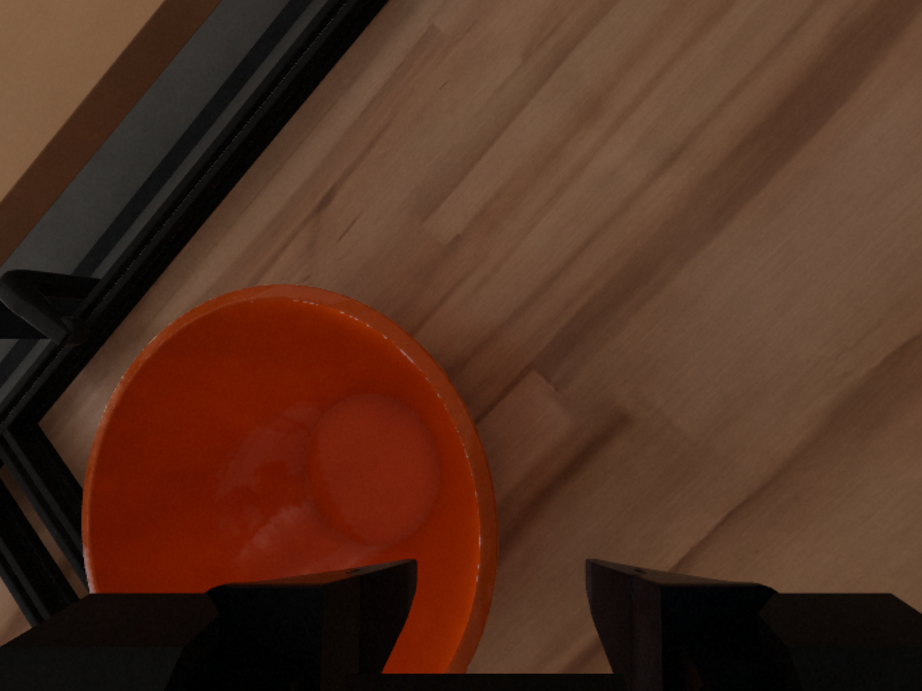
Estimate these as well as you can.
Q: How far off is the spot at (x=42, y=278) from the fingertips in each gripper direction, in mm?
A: left: 357 millimetres, up: 132 millimetres and forward: 175 millimetres
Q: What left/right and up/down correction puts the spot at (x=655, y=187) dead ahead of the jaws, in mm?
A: right: 90 millimetres and up: 177 millimetres
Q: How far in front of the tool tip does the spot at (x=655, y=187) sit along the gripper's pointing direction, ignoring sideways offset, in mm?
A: ~98 millimetres
